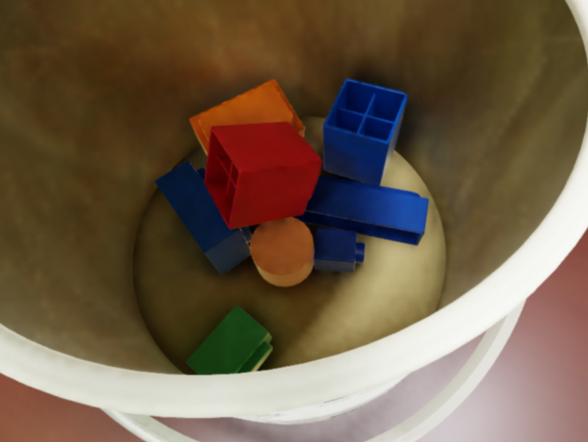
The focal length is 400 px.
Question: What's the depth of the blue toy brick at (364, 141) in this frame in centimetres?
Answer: 18.0

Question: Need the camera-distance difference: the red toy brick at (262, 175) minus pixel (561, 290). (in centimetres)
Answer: -4.4

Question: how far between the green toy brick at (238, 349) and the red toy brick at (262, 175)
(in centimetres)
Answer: 7.3

